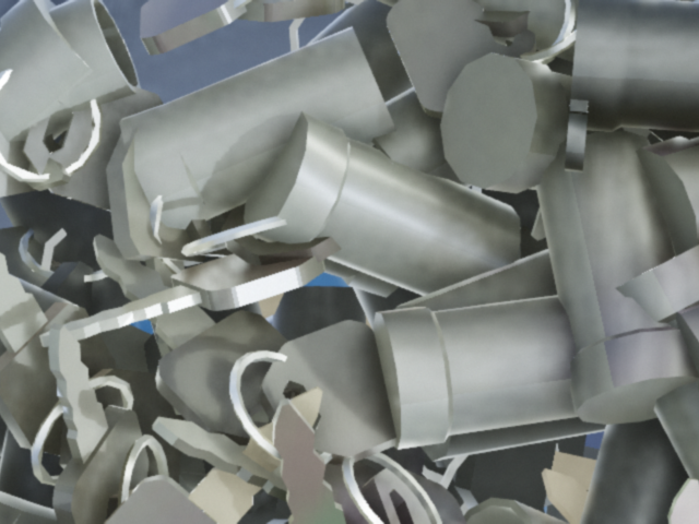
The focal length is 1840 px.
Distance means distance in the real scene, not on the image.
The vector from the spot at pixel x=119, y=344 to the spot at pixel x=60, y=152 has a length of 0.048 m.
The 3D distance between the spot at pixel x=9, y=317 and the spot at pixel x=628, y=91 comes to 0.112 m.
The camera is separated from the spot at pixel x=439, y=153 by 0.331 m.
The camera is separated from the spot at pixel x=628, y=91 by 0.300 m.
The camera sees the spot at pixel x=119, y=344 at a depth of 0.368 m.
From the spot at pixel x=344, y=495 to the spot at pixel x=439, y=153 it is 0.066 m.
